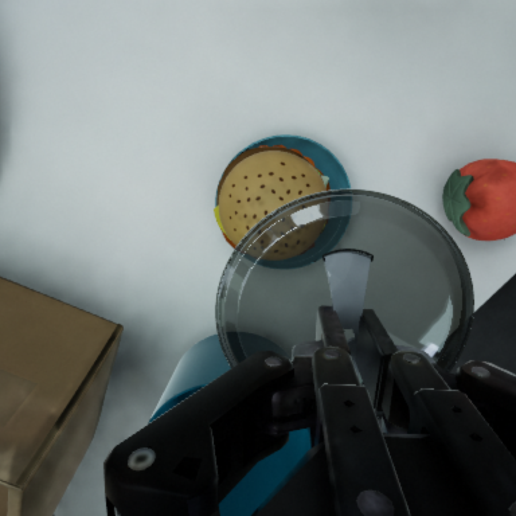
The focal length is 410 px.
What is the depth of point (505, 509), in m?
0.068
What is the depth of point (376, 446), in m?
0.081
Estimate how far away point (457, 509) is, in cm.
7.5
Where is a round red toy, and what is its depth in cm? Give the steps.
Pixel: (509, 194)
Edge pixels: (491, 158), (491, 240)
Span in pixels = 240 - 158 = 82 px
True span ≈ 5.1 cm
Distance = focal length * true span / span in pixels = 410 * 5.1 / 82 = 25.5 cm
